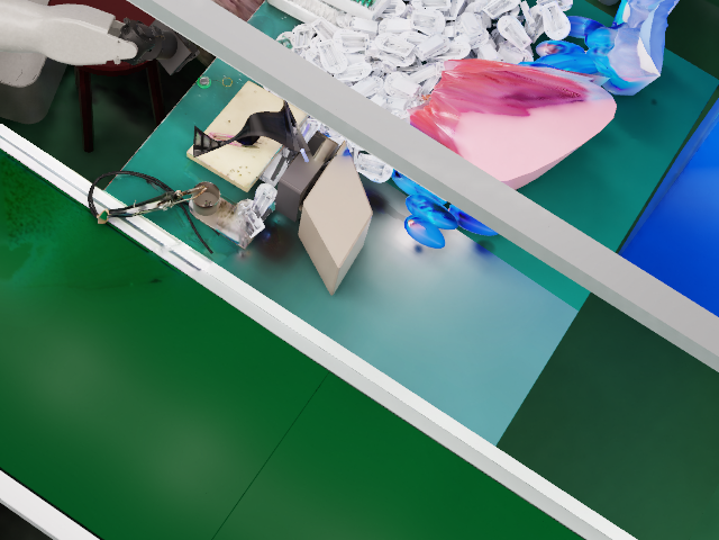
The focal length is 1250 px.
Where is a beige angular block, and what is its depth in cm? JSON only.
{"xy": [344, 201], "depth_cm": 236.3}
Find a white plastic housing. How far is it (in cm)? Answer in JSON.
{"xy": [428, 23], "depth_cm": 259.9}
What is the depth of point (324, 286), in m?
2.445
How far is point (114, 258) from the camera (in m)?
2.417
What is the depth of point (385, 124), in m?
1.375
